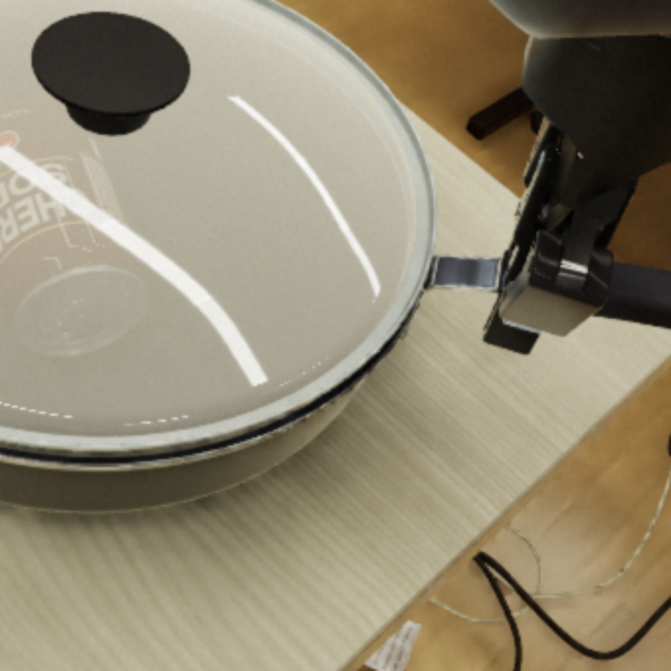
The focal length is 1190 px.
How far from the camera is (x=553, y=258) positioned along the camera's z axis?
0.394 metres

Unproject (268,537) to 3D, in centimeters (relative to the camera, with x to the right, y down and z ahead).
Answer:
(-2.6, 7.9, 47.7)

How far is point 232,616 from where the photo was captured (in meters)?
0.454

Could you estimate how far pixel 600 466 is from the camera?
4.665 ft

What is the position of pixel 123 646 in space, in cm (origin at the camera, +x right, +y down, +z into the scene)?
(-7.6, 11.1, 43.9)

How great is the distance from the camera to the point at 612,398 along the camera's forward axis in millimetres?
555

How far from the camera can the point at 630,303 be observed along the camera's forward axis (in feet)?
1.540

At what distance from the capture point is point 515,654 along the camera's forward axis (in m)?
1.253

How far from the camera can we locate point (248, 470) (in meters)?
0.458

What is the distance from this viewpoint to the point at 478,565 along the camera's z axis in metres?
1.306

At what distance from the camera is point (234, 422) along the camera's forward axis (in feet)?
1.381
